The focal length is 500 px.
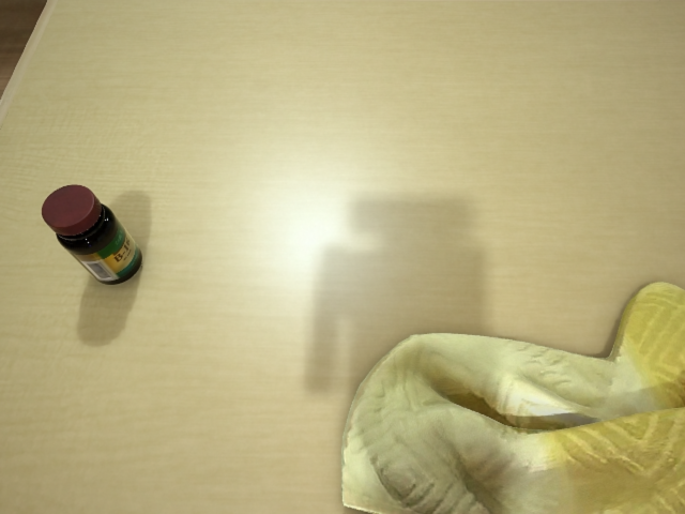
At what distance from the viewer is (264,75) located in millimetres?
585

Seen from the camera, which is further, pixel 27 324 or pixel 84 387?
pixel 27 324

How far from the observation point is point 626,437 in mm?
314

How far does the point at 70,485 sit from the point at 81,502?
0.054 ft

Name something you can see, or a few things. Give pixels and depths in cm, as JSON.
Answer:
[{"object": "dark brown bottle", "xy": [111, 246], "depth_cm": 41.4}, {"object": "maroon bottle cap", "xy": [69, 209], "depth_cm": 38.3}]

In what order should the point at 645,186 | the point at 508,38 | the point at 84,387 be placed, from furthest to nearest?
the point at 508,38
the point at 645,186
the point at 84,387

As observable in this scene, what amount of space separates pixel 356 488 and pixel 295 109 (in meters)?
0.39

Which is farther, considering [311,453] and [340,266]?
[340,266]

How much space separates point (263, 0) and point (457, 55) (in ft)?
0.85

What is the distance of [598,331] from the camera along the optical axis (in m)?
0.43

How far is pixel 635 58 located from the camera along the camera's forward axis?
590mm

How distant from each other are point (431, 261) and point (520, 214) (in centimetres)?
10.3

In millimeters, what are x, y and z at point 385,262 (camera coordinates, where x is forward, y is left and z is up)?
(464, -40, -5)

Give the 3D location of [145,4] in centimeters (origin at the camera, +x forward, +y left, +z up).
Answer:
(65.1, 25.4, 32.5)

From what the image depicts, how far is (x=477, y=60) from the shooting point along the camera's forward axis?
592mm

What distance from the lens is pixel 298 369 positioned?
1.368 feet

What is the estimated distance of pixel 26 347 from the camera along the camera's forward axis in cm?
43.0

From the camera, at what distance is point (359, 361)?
420 millimetres
